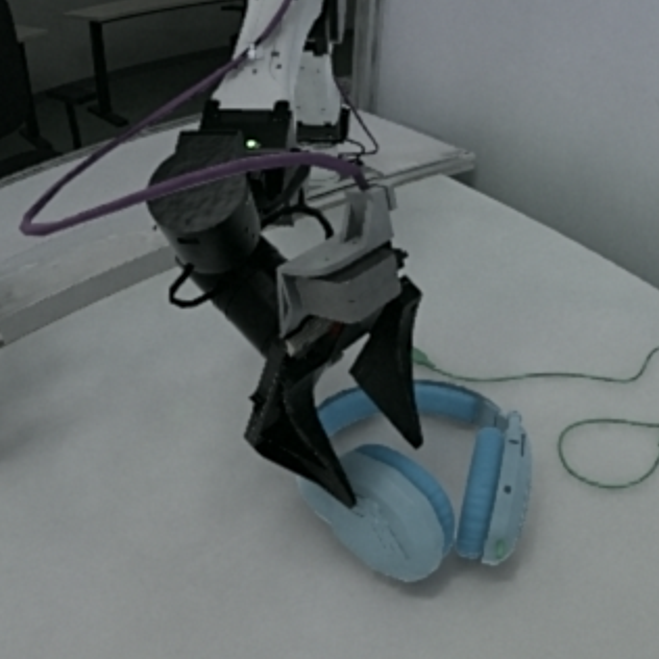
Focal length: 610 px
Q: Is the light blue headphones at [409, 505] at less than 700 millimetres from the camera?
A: yes
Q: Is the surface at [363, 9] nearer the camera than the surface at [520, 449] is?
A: no
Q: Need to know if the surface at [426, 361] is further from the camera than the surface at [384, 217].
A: yes
